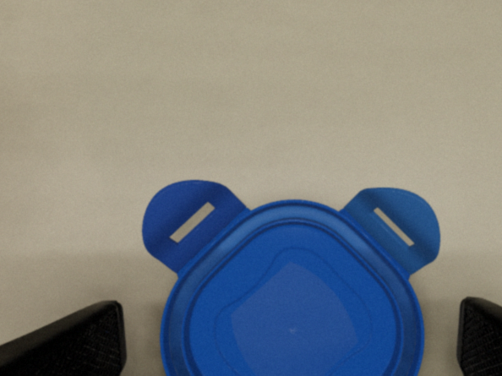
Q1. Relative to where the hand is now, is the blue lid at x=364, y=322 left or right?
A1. right

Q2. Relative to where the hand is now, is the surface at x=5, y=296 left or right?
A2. left

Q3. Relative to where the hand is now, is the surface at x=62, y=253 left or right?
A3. left

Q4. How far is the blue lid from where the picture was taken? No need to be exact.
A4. 13 cm

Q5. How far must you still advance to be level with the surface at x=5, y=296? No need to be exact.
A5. 2 cm

